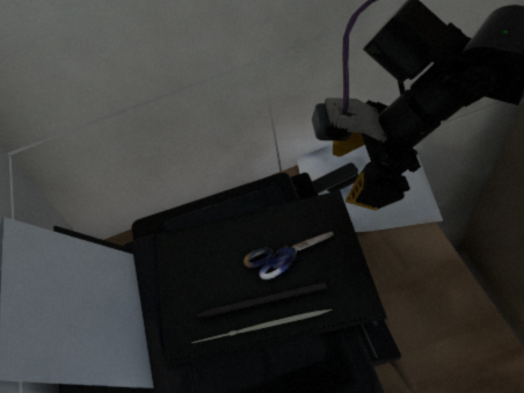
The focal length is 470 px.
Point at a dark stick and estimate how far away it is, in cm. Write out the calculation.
Location: (248, 304)
Edge pixels: (195, 316), (326, 285)
Apparent size = √((326 - 195)² + (316 - 285)²) = 135 px
True size ≈ 18.4 cm
Distance from the camera = focal length × true size / apparent size = 470 × 18.4 / 135 = 64.1 cm
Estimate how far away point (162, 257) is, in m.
0.724
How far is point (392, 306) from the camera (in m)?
0.757
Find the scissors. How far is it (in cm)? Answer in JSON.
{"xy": [283, 257], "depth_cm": 67.3}
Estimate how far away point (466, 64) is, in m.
0.447
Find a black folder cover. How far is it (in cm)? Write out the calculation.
Location: (201, 260)
Edge pixels: (160, 299), (363, 254)
Apparent size = √((363 - 160)² + (299 - 254)²) = 208 px
True size ≈ 29.8 cm
Distance from the camera = focal length × true size / apparent size = 470 × 29.8 / 208 = 67.3 cm
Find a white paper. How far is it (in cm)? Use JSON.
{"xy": [45, 304], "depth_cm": 57.4}
